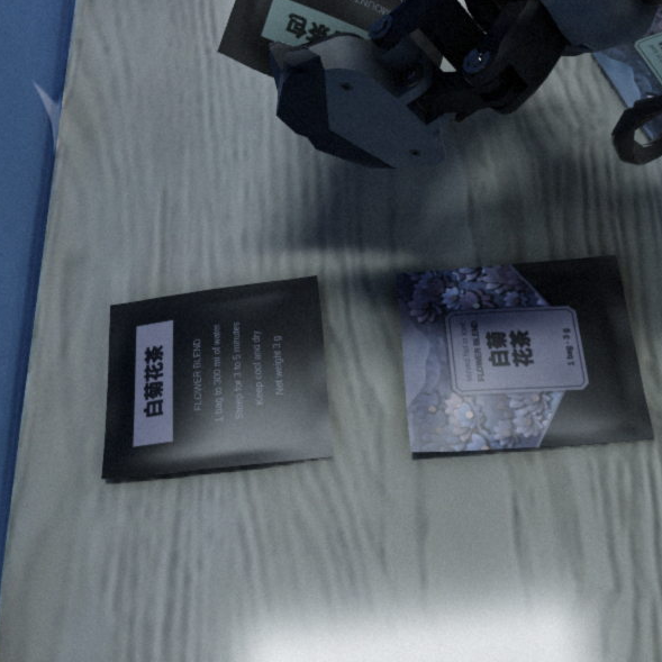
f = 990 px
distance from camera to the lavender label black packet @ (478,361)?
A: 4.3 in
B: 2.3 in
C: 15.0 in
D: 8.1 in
C: 15.0 in
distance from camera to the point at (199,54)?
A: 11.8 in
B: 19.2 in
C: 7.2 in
B: 19.2 in
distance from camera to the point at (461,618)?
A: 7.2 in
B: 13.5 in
B: 13.5 in
